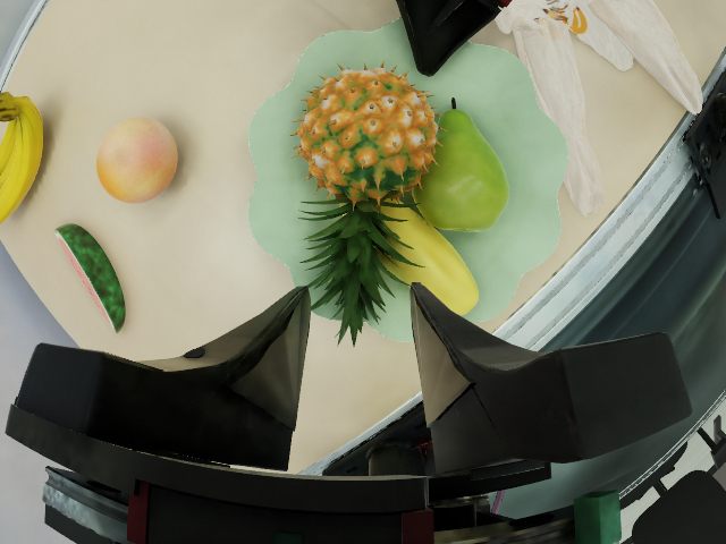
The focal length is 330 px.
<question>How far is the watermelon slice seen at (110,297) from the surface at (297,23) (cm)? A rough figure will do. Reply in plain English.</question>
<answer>34 cm</answer>
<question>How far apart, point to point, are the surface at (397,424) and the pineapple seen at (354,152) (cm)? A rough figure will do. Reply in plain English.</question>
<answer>Best guess: 28 cm.</answer>
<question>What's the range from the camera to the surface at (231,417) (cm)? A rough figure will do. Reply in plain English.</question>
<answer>About 7 cm from the camera.</answer>
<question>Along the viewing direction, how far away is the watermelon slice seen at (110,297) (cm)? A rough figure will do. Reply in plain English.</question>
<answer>I'd say 29 cm.</answer>
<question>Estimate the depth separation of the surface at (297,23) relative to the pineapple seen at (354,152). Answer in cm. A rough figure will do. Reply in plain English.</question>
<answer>6 cm behind.</answer>
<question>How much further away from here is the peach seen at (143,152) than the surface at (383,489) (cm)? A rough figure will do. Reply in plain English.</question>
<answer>The peach seen at (143,152) sits 18 cm further back.</answer>
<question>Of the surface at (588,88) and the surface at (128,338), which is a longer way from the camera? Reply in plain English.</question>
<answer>The surface at (128,338) is more distant.</answer>
